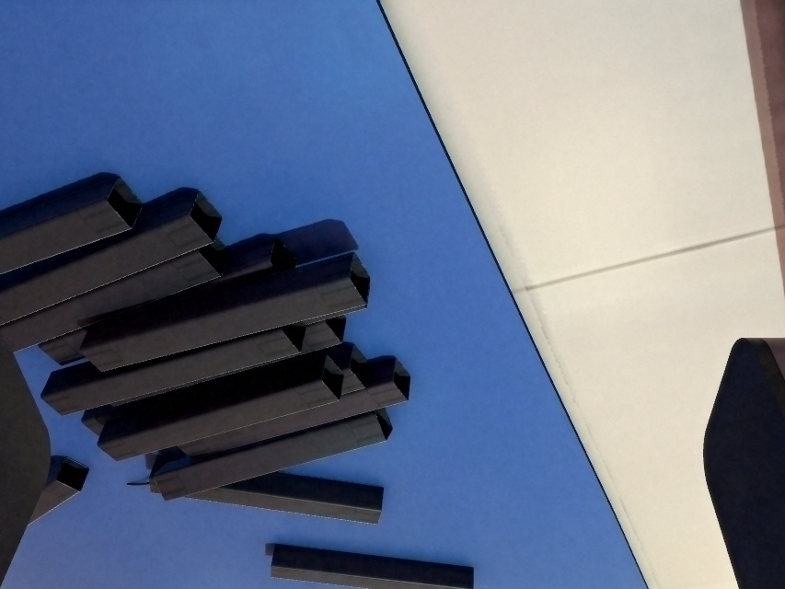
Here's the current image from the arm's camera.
Query: Longest visible extent of the black square tube near (252, 304)?
Result: 6.6 inches
Query: Would a 0.56 inches slot accommodate the black square tube near (252, 304) widthwise?
Result: no
Query: What is the Euclidean distance between the black square tube near (252, 304) and the dark square tube near (87, 307)?
Result: 4.3 inches
